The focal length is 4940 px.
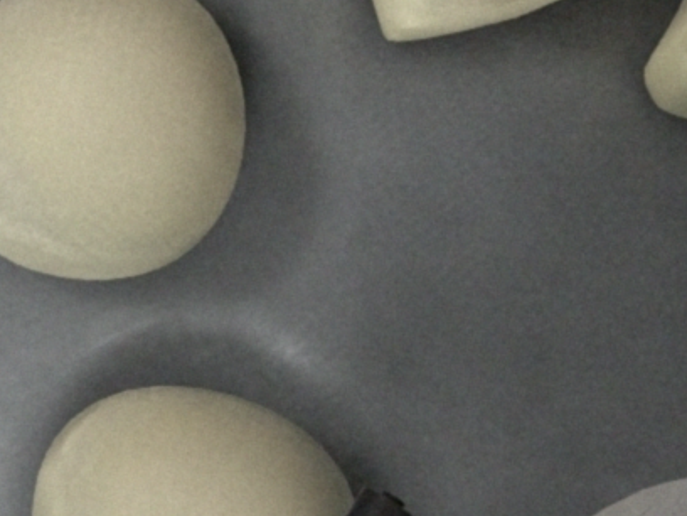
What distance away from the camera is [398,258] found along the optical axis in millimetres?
1020

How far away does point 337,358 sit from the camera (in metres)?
1.016

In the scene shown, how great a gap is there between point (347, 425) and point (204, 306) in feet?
0.126

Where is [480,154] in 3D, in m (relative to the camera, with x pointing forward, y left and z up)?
(1.025, -0.028, 0.021)

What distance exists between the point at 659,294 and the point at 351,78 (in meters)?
0.078

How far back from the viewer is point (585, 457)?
1.024 metres

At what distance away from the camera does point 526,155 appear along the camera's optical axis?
1026mm

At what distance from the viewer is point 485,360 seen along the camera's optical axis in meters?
1.022

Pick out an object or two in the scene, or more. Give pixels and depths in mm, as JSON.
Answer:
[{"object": "cream dough ball", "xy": [125, 501], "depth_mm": 968}]

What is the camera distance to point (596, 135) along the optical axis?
1.029 metres

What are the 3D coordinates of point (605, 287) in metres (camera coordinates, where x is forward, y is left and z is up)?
(1.027, -0.054, -0.006)

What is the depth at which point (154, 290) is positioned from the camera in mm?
1011

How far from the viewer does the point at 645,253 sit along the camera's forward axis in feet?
3.376
